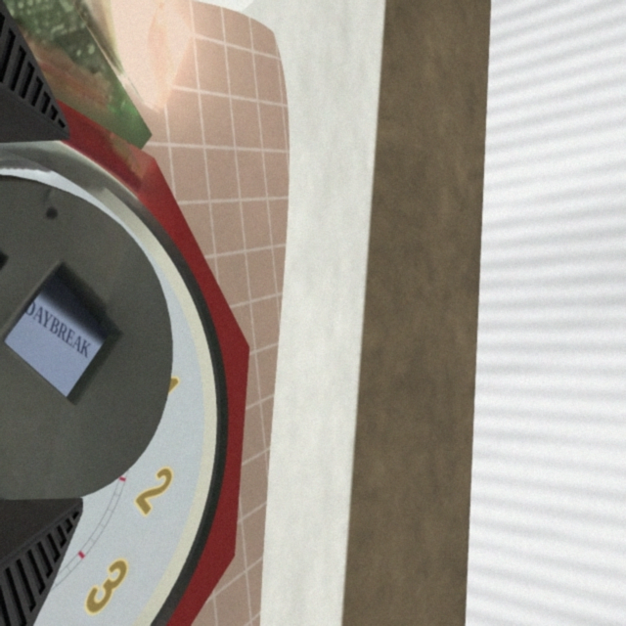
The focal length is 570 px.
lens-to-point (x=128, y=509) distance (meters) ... 0.386
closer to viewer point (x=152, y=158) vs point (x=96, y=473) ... point (x=96, y=473)
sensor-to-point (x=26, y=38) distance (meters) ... 0.372
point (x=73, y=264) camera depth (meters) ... 0.353
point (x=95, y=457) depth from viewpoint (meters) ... 0.346
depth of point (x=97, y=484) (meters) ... 0.344
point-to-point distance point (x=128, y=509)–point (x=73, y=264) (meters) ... 0.169
